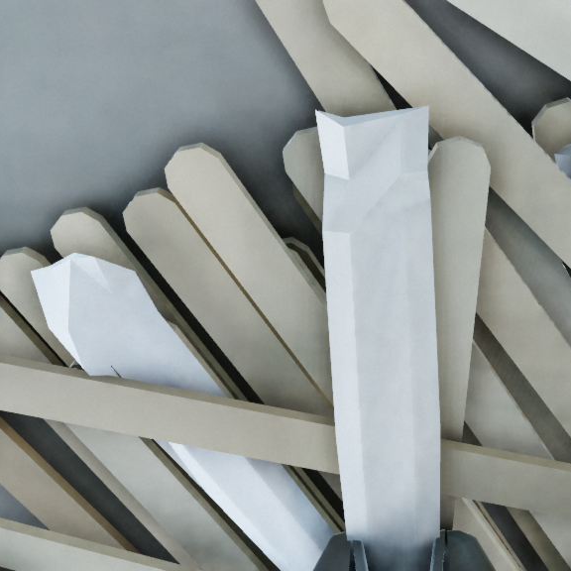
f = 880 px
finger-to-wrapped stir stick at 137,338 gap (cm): 3.8
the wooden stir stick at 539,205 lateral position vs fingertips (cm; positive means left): -1.3
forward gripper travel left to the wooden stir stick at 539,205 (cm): 0.8
